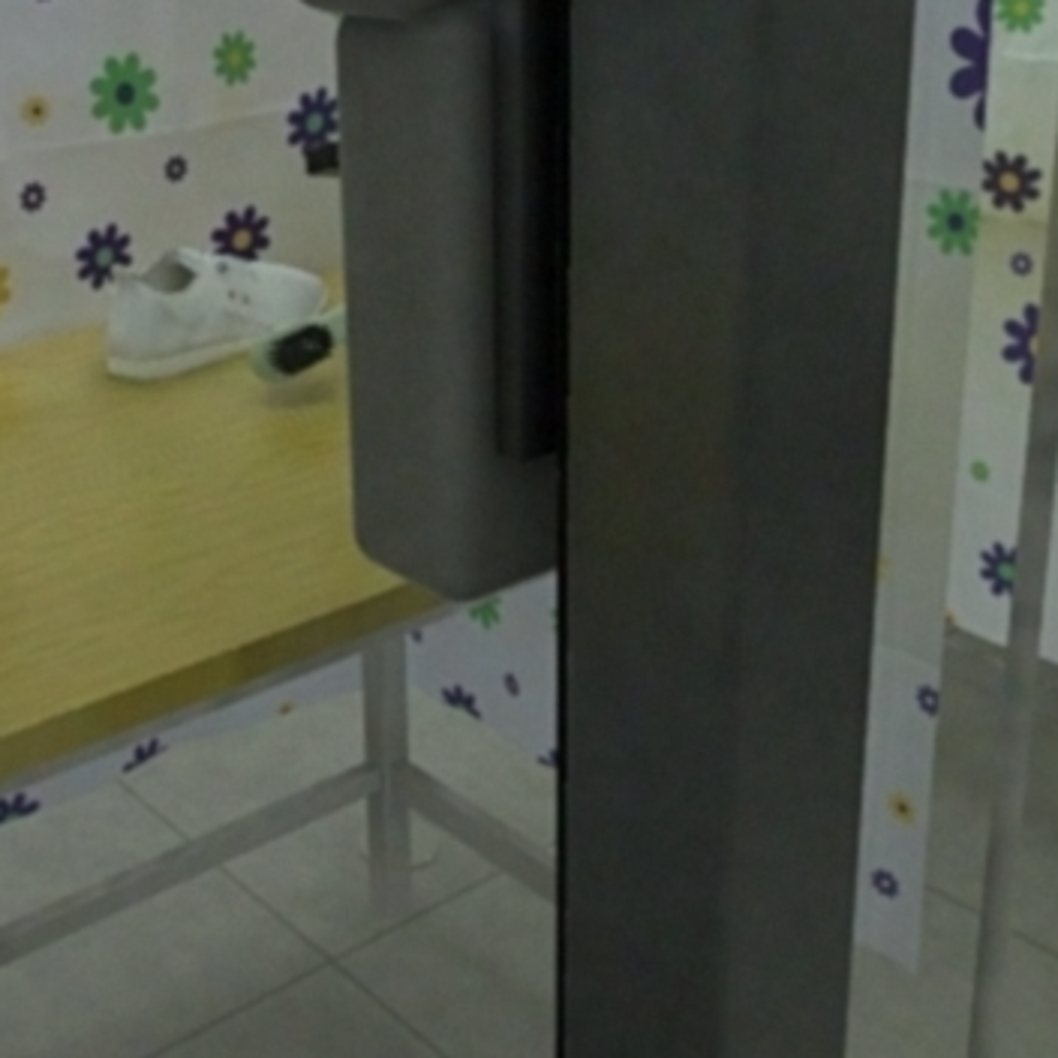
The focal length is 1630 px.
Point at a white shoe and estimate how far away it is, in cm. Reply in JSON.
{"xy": [202, 308], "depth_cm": 137.7}
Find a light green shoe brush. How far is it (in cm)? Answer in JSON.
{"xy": [287, 362], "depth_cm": 125.8}
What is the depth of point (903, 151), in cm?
67.0
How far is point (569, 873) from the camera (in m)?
0.80
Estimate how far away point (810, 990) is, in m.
0.77
